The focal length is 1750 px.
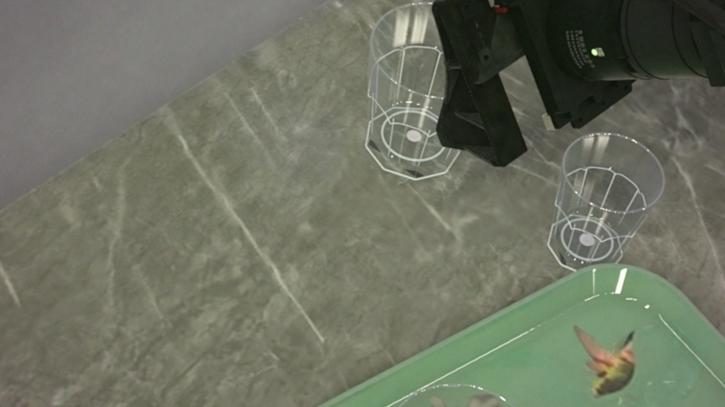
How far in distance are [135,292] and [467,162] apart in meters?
0.242

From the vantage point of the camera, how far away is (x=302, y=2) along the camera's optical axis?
3.926 feet

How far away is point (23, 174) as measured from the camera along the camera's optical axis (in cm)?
106.2

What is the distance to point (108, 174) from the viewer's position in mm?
1097

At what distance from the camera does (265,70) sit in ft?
3.847

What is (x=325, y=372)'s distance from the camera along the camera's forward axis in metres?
1.028

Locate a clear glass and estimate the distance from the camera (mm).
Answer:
[601, 208], 1040 mm

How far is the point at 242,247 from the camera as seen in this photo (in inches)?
42.39

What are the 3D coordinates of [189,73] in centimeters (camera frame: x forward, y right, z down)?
(113.9, -11.3, -8.5)

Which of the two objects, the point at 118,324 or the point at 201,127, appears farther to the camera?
the point at 201,127

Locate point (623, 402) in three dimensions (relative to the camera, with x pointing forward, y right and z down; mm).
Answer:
(1039, 155, 119)

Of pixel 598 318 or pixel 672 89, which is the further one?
pixel 672 89

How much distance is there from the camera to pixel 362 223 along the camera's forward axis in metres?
1.102

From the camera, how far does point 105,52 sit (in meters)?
1.046

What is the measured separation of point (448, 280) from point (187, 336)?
0.551 ft

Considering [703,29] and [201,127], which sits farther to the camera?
[201,127]

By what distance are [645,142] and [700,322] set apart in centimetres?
16.2

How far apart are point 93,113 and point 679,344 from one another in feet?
1.272
